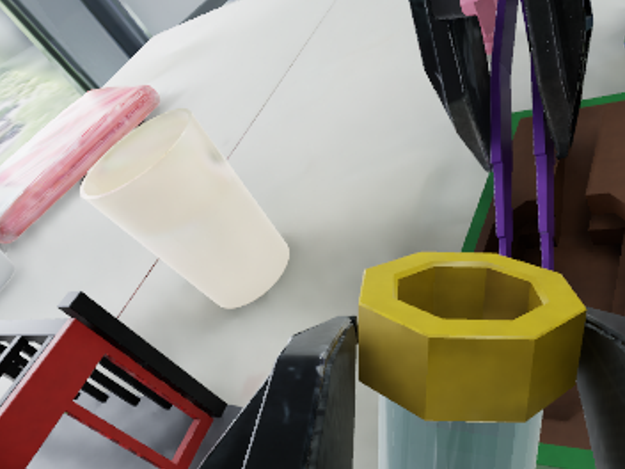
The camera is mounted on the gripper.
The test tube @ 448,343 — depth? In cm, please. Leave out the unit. 7.5
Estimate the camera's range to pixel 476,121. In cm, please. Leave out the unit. 18.7
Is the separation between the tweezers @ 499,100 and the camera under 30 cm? yes
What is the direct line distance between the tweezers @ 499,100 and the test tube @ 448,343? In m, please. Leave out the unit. 0.141
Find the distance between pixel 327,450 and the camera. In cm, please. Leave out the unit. 6.7
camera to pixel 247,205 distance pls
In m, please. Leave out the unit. 0.294
